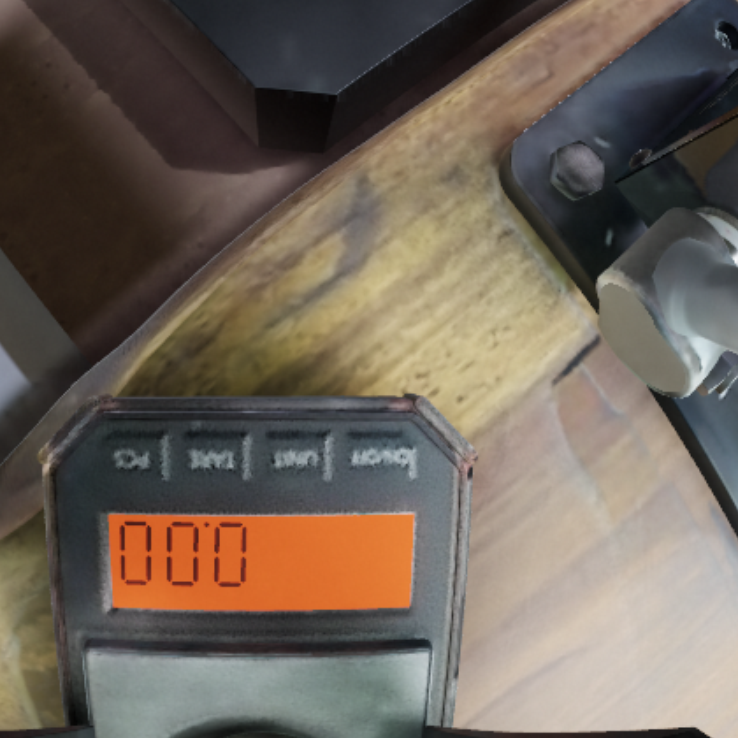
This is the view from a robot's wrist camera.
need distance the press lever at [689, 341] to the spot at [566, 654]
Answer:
Approximately 9.5 centimetres.
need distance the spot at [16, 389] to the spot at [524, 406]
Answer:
Approximately 52.3 centimetres.
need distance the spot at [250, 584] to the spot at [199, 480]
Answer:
Approximately 2.3 centimetres.
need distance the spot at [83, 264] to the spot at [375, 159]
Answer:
Approximately 81.1 centimetres.
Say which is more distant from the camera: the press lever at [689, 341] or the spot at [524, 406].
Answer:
The spot at [524, 406].
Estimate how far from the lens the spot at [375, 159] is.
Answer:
Approximately 16.4 centimetres.
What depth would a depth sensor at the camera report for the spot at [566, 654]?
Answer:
Approximately 17.1 centimetres.
